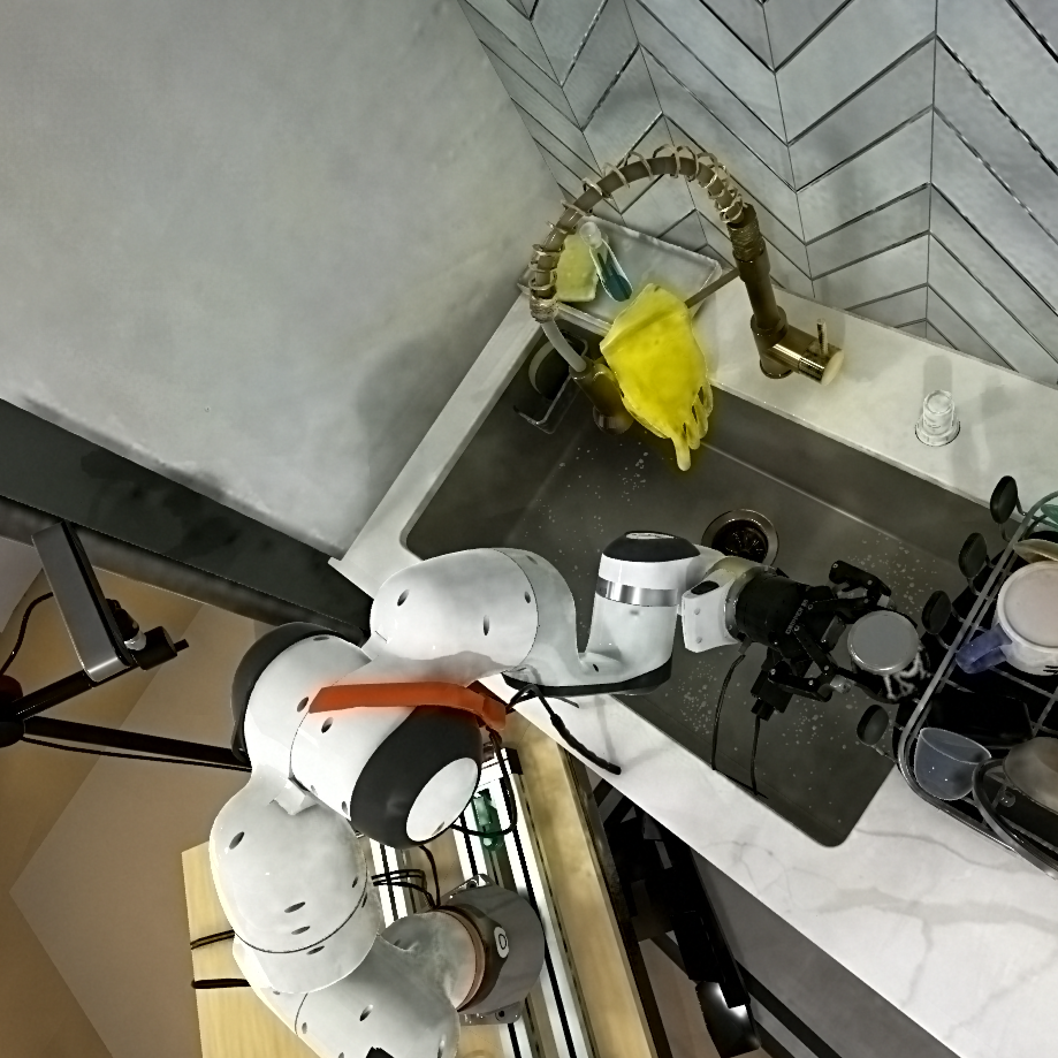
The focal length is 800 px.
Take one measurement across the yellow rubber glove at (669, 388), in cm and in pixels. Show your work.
True size: about 18.8 cm
Endpoints: (632, 301), (695, 448)
Size in the image = sqrt((695 - 632)^2 + (448 - 301)^2) = 160 px
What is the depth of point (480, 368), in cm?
118.0
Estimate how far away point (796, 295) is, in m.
1.016
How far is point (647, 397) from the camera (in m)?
0.871
